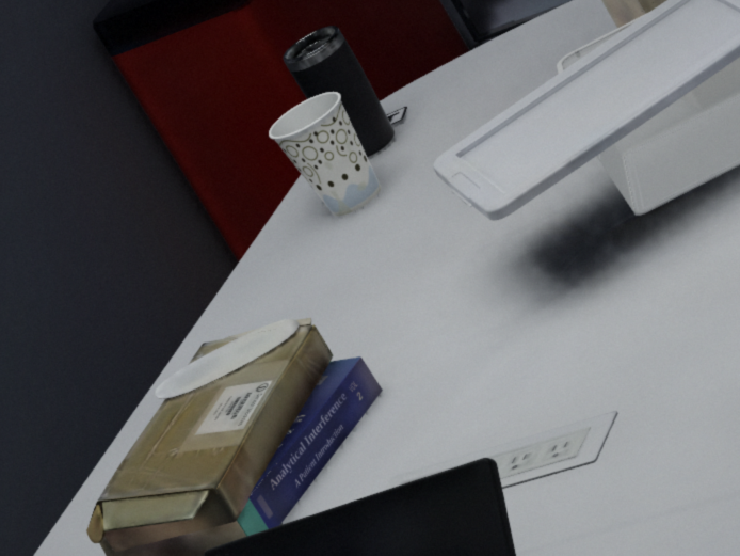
**Question:** How far does the camera sit from the white plastic lid? A rough figure will do. Answer in a sentence.
**Answer:** The camera is 3.0 meters from the white plastic lid.

**Question:** Would a ruler show the paper cup at (348, 169) as wider than 0.2 meters? (Y/N)
**Answer:** N

**Question:** What's the depth to the brown cardboard box at (189, 457)? A rough figure will do. Tell me briefly.
**Answer:** 2.9 meters from the camera.

